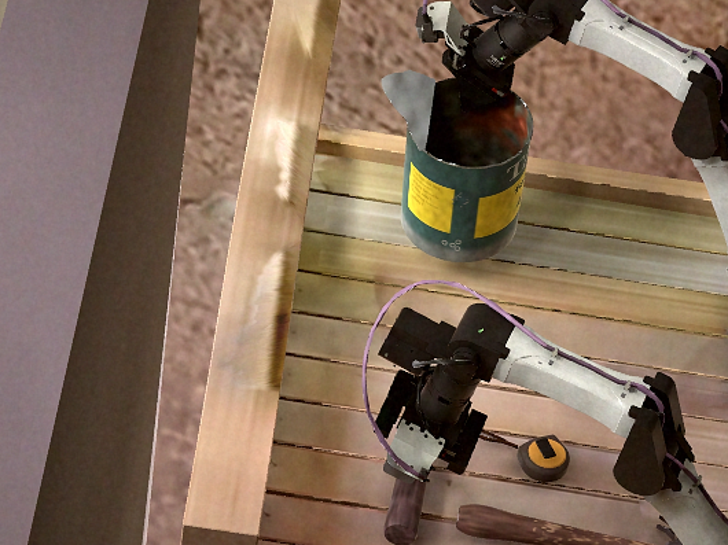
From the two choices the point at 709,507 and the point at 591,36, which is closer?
the point at 709,507

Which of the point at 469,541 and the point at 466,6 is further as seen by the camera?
the point at 466,6

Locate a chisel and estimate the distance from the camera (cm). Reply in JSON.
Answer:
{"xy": [401, 504], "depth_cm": 420.1}

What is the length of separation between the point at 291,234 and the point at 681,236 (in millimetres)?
896

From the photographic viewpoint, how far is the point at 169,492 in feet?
16.819

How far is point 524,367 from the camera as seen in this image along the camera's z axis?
3875 millimetres

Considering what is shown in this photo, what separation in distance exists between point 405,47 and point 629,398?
207.5cm

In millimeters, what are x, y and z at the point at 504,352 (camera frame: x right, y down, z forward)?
(169, 95, 3868)

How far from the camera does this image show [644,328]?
452.3 centimetres

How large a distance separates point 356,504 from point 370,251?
0.457 m

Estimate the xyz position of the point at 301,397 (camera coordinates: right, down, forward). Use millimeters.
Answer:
(-84, 169, 4363)

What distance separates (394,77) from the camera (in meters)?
4.431

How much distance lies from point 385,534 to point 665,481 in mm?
452

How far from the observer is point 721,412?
443.3 cm

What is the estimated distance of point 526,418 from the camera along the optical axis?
14.386 feet

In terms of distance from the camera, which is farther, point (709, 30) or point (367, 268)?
point (709, 30)

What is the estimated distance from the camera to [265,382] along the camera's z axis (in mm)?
3777

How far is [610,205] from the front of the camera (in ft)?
15.357
